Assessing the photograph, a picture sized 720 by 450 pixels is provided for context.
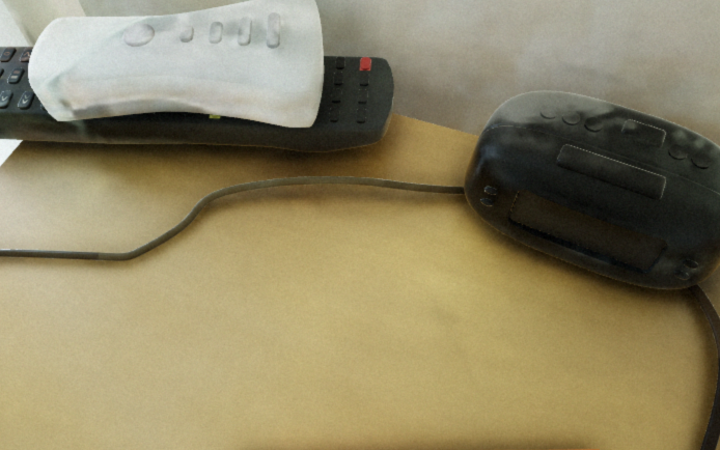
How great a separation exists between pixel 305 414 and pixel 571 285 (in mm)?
120

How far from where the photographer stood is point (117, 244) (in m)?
0.259

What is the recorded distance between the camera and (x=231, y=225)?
0.864 feet

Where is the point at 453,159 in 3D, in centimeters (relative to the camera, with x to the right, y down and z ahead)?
(4.4, -3.1, 28.2)

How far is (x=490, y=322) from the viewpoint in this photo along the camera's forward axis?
0.237 m

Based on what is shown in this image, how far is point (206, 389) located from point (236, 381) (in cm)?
1.1

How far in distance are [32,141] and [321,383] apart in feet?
0.625

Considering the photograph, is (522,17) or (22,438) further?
(522,17)

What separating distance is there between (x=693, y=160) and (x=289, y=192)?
165mm

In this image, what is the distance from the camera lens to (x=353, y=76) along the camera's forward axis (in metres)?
0.279

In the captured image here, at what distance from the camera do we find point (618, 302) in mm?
242

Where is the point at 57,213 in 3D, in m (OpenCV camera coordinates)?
(-0.138, -0.005, 0.268)

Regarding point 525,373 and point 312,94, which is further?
point 312,94

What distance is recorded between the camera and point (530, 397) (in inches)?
8.71

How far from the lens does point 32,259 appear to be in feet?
0.836

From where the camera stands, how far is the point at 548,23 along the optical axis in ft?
0.916

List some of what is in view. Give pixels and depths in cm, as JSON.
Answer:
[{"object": "black alarm clock", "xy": [585, 186], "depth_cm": 22.5}, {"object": "white remote control", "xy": [106, 76], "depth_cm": 24.7}]

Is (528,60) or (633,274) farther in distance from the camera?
(528,60)
